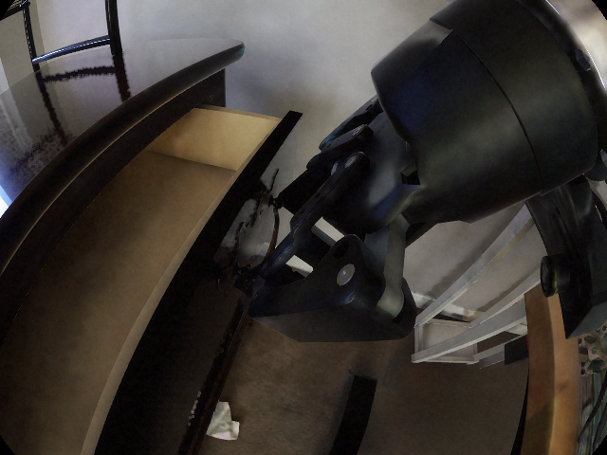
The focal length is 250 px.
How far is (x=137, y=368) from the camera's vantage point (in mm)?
73

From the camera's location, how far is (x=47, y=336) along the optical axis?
0.116m

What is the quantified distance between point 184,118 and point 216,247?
0.173m

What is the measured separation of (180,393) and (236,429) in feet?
2.236

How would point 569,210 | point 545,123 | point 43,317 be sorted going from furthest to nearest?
point 43,317
point 569,210
point 545,123

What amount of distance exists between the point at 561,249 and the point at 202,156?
30.0 centimetres

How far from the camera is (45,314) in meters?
0.126

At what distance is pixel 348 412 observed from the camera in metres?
0.540

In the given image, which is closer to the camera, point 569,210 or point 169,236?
point 569,210

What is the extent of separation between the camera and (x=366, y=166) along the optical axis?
0.090 m

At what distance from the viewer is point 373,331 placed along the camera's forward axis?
0.208 ft

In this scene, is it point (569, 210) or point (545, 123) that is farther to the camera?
point (569, 210)

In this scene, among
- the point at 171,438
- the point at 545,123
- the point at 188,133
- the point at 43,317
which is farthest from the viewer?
the point at 188,133

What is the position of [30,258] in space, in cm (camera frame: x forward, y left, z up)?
(7.5, 14.0, -1.6)

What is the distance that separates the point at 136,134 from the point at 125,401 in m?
0.154

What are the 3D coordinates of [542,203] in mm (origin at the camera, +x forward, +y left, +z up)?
(90, -124, 13)

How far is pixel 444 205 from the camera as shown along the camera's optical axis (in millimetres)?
66

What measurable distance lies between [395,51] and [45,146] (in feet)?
0.543

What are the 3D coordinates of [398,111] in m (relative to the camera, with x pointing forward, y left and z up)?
(0.061, -0.026, 0.032)

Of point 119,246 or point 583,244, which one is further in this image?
point 119,246

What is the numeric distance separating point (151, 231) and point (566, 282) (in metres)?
0.279

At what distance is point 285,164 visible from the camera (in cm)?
20.6

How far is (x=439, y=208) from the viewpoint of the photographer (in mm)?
68
